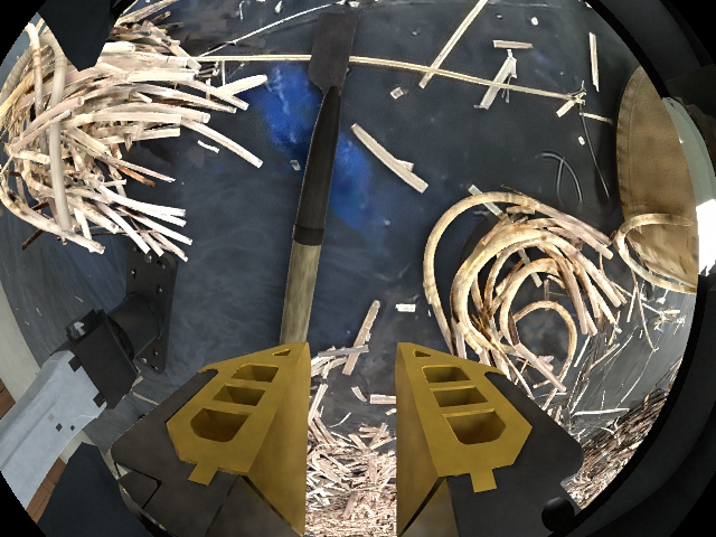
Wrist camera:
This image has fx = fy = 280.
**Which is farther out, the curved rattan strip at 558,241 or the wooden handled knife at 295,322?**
The wooden handled knife.

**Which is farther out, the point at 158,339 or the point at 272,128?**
The point at 158,339.

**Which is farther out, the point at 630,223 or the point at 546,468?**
The point at 630,223.

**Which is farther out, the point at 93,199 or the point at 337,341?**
The point at 337,341.

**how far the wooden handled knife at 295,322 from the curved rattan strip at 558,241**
25.4 centimeters.

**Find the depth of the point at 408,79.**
20.7 centimeters.

